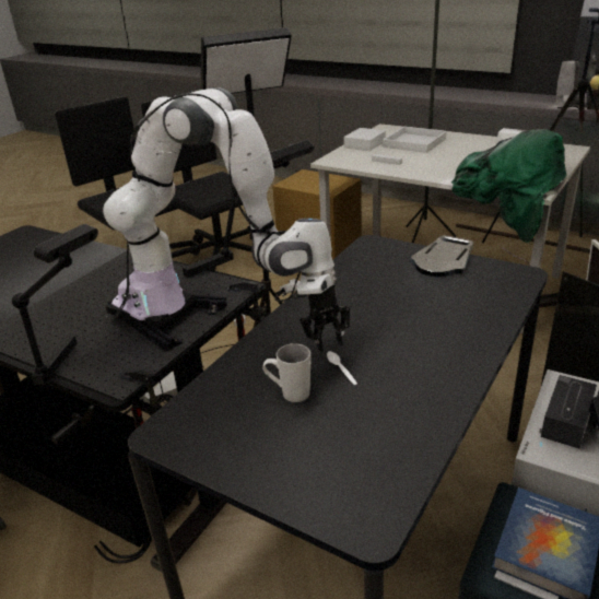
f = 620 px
Are the camera and the blue book at pixel (536,540) separated by more than 4 meters? Write 1 for yes and 0 for no.
=> 0
What's the range from the camera to the white mug at pixel (296,360)?
=> 1.57 meters or so.
From the camera's point of view, is the black box at pixel (571,431) more than 0.66 meters away? Write 1 for yes and 0 for no.
=> 1
